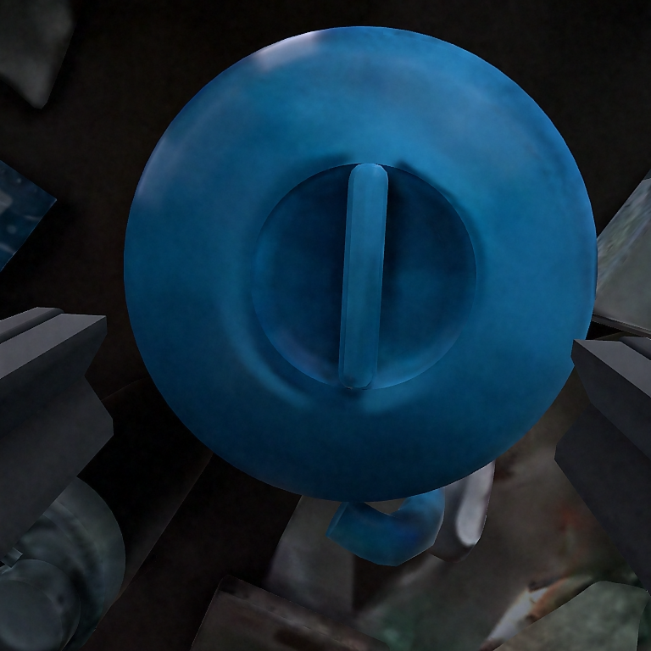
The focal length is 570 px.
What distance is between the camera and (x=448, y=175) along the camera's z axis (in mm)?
146

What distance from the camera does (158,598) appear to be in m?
0.38

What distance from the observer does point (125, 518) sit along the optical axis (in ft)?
0.72

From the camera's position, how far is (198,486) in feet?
1.22

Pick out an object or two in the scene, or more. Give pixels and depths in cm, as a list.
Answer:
- blue jug (384, 533): 17.8 cm

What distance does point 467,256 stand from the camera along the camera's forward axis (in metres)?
0.15

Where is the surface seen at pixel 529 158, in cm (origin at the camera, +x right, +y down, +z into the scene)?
(5.4, -4.4, 15.2)

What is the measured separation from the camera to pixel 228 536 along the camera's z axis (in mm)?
374

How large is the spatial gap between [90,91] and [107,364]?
0.542ft

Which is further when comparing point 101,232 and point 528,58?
point 101,232

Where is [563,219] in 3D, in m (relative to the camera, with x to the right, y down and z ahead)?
(0.065, -0.029, 0.155)

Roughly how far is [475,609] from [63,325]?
1.198 feet

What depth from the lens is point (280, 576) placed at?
0.38 m

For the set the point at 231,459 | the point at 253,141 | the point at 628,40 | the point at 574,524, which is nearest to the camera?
the point at 253,141

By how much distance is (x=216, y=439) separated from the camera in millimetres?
170

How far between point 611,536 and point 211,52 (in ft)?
1.11

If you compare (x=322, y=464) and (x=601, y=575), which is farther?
(x=601, y=575)

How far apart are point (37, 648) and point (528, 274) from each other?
0.19m
